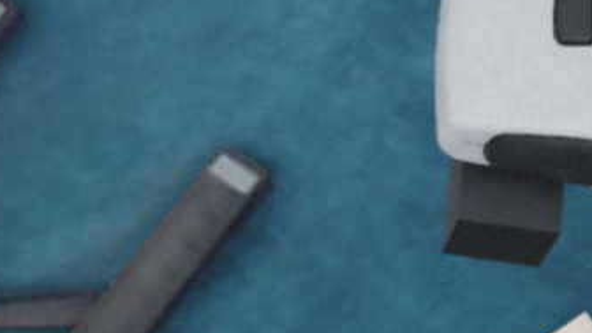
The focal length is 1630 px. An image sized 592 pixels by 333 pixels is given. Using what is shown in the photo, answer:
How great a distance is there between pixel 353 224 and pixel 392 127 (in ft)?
0.177

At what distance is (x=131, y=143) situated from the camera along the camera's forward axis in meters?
0.832

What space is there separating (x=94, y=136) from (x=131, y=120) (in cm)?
2.0

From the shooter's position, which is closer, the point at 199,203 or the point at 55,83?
the point at 199,203

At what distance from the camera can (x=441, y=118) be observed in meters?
0.378

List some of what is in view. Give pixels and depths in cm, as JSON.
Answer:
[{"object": "folding laptop stand", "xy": [133, 312], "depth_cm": 78.3}]

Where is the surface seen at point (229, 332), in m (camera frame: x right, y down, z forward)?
(-0.032, 0.080, 0.788)

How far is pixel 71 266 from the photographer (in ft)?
2.670

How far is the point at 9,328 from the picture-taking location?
31.81 inches

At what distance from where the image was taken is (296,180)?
0.810m

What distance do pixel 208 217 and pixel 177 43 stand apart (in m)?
0.106

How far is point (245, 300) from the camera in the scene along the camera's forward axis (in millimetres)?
793

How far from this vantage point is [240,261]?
2.625 ft

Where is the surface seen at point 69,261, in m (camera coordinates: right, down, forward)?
(-0.112, 0.047, 0.815)

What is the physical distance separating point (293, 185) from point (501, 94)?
44.2 centimetres

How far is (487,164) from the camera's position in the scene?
0.387 meters

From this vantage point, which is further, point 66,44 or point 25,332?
point 66,44
